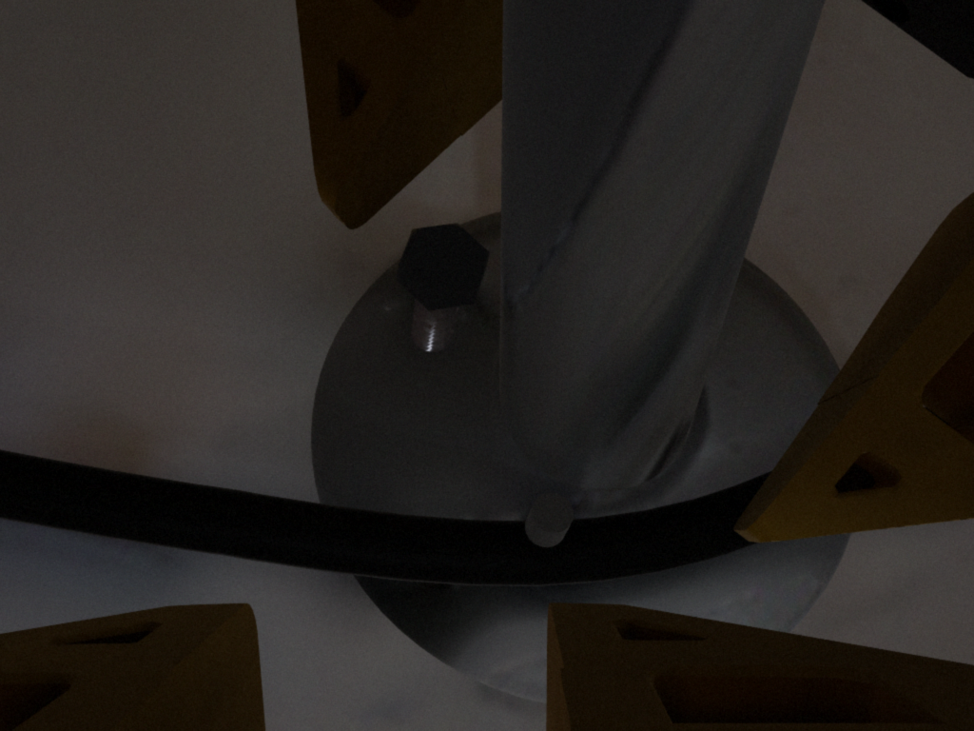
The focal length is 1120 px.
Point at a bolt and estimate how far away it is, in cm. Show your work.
Location: (452, 272)
Endpoints: (397, 272), (476, 298)
Apparent size = √((476 − 397)² + (298 − 272)²) = 83 px
Real size ≈ 1.0 cm
Distance = focal length × real size / apparent size = 1120 × 1.0 / 83 = 13.5 cm
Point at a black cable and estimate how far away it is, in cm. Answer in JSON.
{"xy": [431, 556], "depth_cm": 13.1}
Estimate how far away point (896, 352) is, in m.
0.112
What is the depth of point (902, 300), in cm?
13.6
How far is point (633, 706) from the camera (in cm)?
4.8
